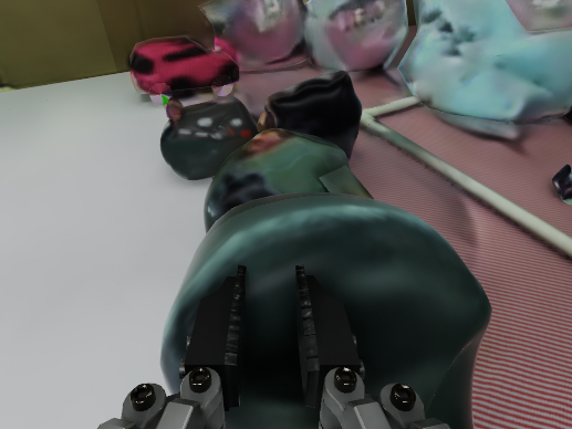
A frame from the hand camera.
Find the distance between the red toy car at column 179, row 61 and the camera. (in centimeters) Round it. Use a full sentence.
The camera is separated from the red toy car at column 179, row 61 by 73 cm.

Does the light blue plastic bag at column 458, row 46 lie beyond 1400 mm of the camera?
no

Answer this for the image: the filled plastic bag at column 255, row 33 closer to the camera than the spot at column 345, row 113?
no

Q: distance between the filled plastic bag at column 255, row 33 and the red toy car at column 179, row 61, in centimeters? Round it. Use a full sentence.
The filled plastic bag at column 255, row 33 and the red toy car at column 179, row 61 sit about 24 cm from each other.

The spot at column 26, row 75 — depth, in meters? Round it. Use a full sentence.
The range from the camera to the spot at column 26, row 75 is 0.81 m.

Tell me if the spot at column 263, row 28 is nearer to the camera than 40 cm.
no

